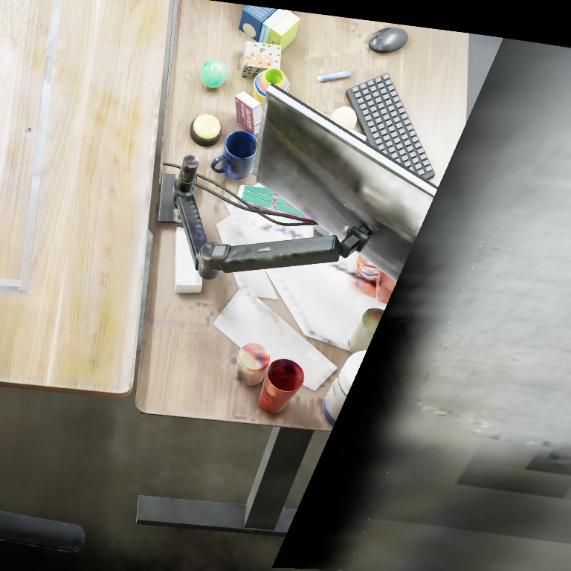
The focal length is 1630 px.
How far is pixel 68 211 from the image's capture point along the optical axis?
3.67 meters

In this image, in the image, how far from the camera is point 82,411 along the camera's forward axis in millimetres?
4381

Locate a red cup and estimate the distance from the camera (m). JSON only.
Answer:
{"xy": [279, 370], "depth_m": 3.521}

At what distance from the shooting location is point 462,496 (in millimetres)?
3817

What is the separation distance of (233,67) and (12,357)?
1.01 metres

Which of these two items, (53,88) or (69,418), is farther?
(69,418)

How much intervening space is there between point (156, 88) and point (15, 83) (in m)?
0.33

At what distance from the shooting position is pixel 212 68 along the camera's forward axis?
12.921 ft

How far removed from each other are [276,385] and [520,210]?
96.8cm

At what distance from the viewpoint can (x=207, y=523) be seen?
424.0 centimetres

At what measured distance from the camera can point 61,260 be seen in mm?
3598

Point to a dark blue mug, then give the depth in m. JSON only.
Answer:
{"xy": [232, 168], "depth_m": 3.809}

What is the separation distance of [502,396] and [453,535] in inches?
30.07

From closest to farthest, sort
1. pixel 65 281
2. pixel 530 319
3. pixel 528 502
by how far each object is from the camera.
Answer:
pixel 530 319 < pixel 65 281 < pixel 528 502

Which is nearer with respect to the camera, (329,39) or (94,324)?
(94,324)

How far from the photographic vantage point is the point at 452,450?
3.61m

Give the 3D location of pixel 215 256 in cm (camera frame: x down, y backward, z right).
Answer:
(-6.3, -352.0, -15.2)

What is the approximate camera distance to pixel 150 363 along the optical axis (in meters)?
3.58

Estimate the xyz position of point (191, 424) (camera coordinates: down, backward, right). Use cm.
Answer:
(37.7, -441.2, -25.4)
